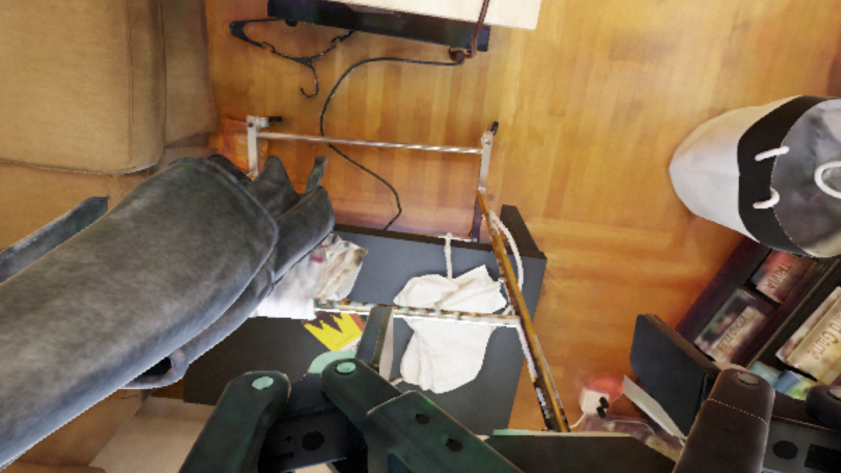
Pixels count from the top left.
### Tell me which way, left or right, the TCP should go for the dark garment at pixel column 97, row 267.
Hmm, left.

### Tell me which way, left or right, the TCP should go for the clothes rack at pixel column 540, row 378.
Hmm, right.

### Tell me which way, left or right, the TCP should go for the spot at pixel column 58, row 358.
Hmm, left.

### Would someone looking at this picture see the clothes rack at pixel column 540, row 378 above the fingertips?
No.

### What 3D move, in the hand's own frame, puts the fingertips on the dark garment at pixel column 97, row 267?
Move 0.271 m to the left, 0.032 m down and 0.140 m forward.

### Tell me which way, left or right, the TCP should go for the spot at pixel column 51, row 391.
Hmm, left.

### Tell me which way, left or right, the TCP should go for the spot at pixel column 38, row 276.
Hmm, left.

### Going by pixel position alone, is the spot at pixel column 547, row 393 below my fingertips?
Yes.

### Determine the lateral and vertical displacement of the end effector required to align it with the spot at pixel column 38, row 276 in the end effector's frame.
Aligning the claw with the spot at pixel column 38, row 276 in the gripper's own frame takes 0.293 m to the left and 0.029 m down.

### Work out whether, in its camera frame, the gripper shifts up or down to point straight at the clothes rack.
Direction: down.

